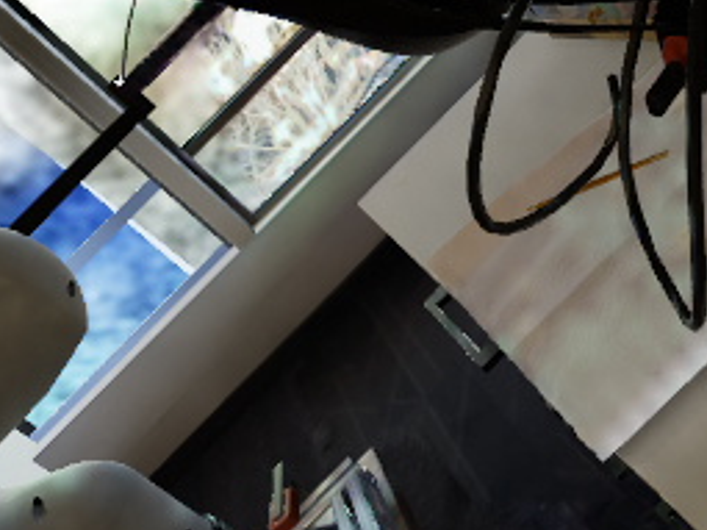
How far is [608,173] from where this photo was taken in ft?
2.074

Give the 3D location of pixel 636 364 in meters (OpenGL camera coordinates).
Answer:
(0.162, -0.057, -0.451)

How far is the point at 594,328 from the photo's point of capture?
50.5 cm

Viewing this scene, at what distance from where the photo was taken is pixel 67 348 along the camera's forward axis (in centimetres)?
49.4

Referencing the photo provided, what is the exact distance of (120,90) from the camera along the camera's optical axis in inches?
49.11

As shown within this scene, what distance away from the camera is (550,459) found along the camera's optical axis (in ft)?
5.921

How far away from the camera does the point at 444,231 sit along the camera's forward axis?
0.805 meters

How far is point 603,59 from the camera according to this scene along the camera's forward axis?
31.98 inches

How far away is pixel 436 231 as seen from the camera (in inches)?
32.31

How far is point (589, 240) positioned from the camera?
1.913 ft
